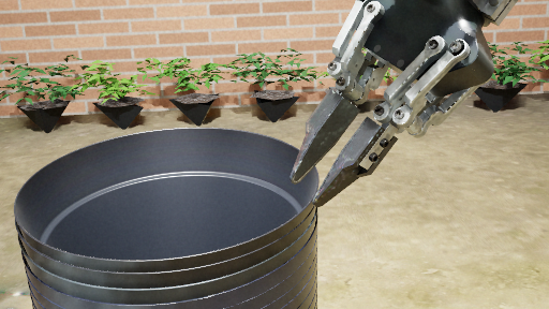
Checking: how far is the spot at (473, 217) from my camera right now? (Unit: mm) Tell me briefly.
Looks like 1755 mm.

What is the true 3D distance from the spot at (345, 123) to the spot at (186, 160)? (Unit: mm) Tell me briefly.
approx 239 mm

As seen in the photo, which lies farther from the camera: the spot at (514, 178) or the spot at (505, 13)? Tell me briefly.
Probably the spot at (514, 178).

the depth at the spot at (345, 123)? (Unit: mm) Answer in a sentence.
I'd say 395 mm.

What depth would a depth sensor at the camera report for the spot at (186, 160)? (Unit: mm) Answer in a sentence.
Its depth is about 597 mm.

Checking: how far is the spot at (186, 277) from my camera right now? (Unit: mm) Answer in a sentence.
I'd estimate 396 mm.

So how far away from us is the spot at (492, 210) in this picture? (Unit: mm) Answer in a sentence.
It's about 1794 mm away.

